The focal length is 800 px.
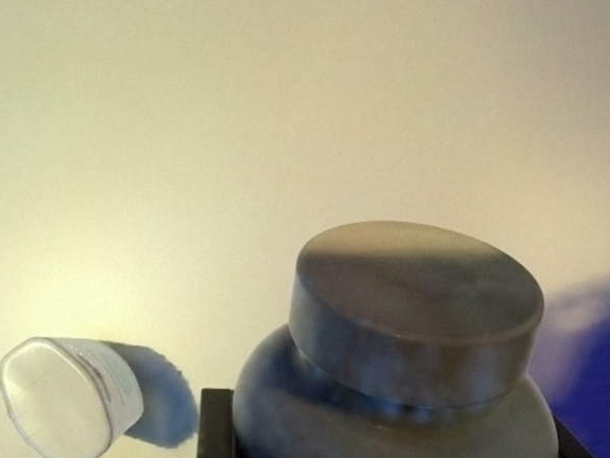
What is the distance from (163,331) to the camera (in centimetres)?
38.4

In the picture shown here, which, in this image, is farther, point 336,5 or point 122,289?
point 336,5

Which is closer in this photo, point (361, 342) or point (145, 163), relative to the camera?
point (361, 342)

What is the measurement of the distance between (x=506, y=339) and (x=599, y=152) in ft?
1.07

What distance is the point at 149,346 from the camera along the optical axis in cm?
38.3

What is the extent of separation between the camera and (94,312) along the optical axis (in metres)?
0.38

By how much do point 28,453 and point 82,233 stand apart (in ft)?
0.35

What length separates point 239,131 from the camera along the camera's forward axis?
40.2 cm

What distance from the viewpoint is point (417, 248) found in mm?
141

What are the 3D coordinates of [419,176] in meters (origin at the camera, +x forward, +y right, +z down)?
(0.408, 0.056, -0.026)

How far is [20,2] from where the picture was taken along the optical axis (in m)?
0.40

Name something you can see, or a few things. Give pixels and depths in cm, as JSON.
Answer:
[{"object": "white bottle", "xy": [132, 399], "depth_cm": 33.7}]

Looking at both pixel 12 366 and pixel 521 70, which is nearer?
pixel 12 366

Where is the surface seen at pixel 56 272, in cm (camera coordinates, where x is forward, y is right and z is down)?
(38.3, -12.2, 2.1)

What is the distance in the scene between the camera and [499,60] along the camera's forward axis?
16.59 inches

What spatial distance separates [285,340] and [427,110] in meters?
0.29

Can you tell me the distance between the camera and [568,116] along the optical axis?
0.42 metres

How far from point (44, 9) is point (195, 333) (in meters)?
0.18
